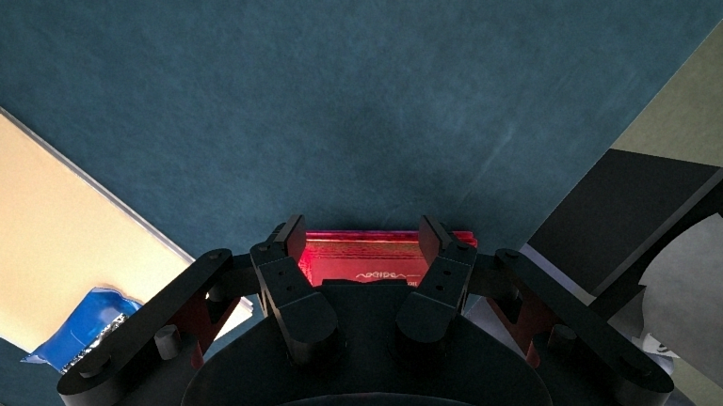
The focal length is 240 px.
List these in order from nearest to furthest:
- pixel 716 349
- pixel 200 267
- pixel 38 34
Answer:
pixel 200 267
pixel 38 34
pixel 716 349

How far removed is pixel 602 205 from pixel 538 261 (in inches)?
11.06

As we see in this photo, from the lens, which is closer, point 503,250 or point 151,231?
point 503,250

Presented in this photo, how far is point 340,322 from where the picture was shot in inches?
2.72

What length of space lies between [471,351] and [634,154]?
12.87 inches

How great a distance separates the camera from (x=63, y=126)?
0.560 ft

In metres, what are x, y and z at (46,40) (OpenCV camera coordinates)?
(-0.198, -0.102, 0.152)

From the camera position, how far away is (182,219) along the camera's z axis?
0.199m

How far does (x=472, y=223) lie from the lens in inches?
7.99

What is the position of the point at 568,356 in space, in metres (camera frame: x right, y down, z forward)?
(0.056, 0.042, 0.066)

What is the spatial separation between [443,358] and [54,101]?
10.84 inches

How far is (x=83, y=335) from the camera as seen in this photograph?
0.687 feet

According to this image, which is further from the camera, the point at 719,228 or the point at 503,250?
the point at 719,228

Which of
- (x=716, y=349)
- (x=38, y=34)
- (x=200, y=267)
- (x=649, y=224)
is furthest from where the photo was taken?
(x=649, y=224)

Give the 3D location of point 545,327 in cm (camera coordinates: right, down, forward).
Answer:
(5.7, 3.9, 7.5)

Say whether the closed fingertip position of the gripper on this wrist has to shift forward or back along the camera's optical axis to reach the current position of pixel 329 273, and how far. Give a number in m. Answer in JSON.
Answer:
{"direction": "forward", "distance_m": 0.051}

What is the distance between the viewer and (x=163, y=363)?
6.4 cm

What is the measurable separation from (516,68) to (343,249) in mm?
177

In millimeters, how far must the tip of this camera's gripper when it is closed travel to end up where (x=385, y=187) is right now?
49

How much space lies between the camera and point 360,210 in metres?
0.198

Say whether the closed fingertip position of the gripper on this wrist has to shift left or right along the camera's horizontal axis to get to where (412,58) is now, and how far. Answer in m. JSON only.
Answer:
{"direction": "right", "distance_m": 0.033}

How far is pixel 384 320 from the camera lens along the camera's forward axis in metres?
0.070

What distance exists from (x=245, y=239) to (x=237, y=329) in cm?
10.9

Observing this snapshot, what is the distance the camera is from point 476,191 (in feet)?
0.630

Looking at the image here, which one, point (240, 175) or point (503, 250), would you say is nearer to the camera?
point (503, 250)

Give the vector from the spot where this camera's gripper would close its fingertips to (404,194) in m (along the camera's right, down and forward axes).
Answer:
(0.034, -0.023, 0.038)
